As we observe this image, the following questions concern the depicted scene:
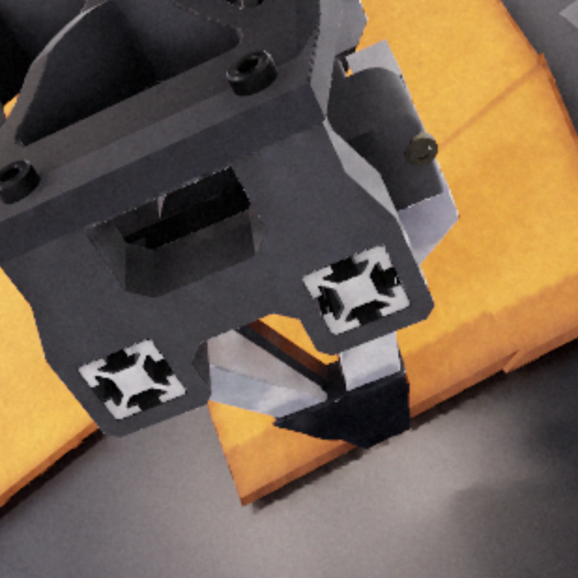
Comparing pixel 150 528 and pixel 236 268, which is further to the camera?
pixel 150 528

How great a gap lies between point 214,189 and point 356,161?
26 mm

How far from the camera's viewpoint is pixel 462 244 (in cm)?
25.1

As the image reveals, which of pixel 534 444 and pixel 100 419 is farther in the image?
pixel 534 444

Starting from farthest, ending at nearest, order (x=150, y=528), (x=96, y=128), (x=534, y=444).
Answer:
1. (x=150, y=528)
2. (x=534, y=444)
3. (x=96, y=128)

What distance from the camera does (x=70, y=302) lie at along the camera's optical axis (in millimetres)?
115

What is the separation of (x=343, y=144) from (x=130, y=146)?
2.5cm

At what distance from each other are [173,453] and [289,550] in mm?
49

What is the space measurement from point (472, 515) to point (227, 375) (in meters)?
0.078

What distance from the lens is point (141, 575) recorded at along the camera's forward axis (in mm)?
256

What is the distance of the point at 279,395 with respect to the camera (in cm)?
18.4

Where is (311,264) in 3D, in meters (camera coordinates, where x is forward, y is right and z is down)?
(0.116, 0.003, -0.003)

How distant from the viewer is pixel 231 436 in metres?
0.258

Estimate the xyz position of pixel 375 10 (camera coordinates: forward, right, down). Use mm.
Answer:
(315, 27, -87)

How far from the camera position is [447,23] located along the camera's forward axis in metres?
0.295

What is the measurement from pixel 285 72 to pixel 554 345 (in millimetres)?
139

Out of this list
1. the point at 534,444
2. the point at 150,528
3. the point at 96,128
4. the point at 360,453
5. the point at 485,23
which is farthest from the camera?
the point at 485,23

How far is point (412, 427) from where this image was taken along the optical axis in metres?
0.238

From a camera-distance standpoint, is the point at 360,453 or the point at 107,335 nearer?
the point at 107,335

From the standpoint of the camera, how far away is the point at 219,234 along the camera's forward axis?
120 mm

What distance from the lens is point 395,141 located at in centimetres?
13.3

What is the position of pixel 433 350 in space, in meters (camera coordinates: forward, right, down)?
(0.240, 0.034, 0.015)

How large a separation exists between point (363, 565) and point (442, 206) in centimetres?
11.0
